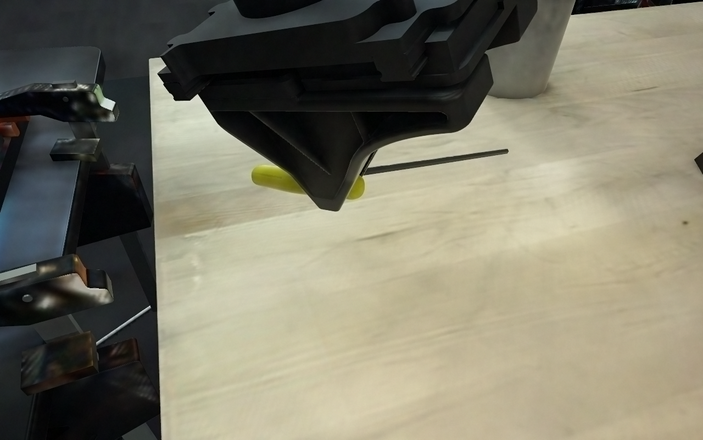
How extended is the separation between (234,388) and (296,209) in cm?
15.0

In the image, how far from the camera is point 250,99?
0.147 metres

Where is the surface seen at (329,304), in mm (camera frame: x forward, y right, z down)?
(297, -14, 55)

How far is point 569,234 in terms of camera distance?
351 millimetres

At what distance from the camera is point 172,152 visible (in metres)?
0.415

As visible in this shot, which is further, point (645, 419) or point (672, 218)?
point (672, 218)

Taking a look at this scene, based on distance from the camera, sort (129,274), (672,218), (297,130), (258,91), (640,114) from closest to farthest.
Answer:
(258,91) → (297,130) → (672,218) → (640,114) → (129,274)

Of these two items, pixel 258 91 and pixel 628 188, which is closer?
pixel 258 91

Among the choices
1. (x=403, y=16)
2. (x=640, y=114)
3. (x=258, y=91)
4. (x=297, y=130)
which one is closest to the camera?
(x=403, y=16)

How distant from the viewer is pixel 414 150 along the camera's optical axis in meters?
0.428

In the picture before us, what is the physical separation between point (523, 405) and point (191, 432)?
177 mm

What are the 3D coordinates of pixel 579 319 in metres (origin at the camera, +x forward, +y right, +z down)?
(0.294, 0.146, 0.064)

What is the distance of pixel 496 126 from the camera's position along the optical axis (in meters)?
0.463

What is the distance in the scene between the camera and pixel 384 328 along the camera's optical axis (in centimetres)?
28.5

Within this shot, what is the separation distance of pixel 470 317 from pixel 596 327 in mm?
79

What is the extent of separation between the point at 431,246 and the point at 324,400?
139 millimetres

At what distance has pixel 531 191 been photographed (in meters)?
0.388

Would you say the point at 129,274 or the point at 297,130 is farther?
the point at 129,274

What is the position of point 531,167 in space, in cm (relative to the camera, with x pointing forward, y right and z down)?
(41.3, 16.2, -4.7)

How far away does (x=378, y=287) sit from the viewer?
30.8 cm

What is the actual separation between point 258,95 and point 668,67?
2.059ft

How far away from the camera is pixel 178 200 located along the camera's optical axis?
36.7cm

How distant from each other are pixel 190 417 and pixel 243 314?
67 millimetres
